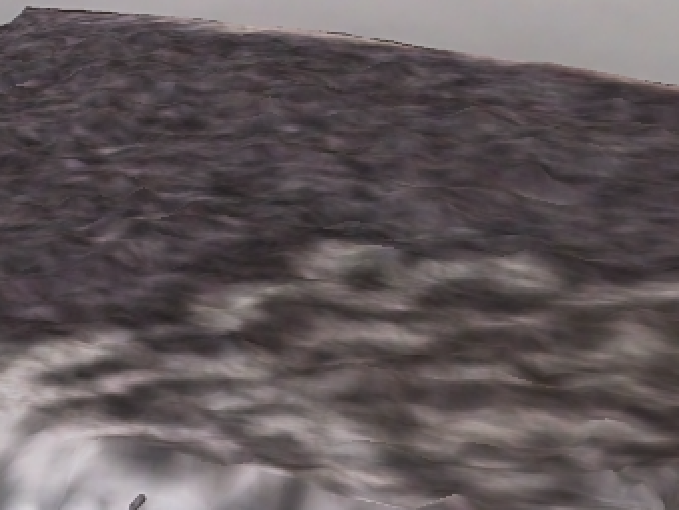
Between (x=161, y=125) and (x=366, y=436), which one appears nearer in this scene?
(x=366, y=436)

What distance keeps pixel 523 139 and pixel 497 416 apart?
0.320 feet

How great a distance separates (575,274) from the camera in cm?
46.6

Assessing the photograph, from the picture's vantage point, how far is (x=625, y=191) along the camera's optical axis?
49.6cm

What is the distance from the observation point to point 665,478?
407 mm

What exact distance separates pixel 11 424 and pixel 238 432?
0.099 ft

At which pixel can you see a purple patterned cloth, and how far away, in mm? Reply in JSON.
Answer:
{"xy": [601, 428], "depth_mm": 420}

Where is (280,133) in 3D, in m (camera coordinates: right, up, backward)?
(-0.009, 0.019, -0.523)

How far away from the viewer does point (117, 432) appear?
0.421 meters

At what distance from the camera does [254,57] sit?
561 millimetres

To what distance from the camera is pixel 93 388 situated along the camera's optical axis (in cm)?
43.4

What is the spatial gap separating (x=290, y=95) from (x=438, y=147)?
0.112 ft

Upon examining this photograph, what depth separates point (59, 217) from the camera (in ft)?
1.603

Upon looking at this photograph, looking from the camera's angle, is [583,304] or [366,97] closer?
[583,304]

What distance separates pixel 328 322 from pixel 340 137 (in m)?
0.076

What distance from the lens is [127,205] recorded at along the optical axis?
1.614ft

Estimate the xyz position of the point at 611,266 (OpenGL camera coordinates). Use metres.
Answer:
(0.037, -0.001, -0.469)

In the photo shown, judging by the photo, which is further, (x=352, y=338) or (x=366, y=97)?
(x=366, y=97)
